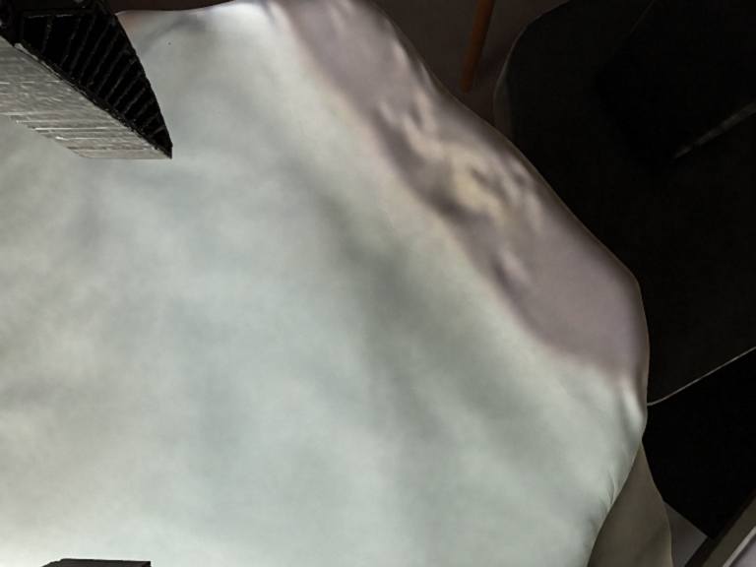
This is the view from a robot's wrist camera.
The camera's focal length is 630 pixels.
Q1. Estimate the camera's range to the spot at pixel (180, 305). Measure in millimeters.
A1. 276

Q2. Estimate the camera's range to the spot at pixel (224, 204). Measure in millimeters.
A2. 280

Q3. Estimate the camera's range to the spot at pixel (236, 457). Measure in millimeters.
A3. 269

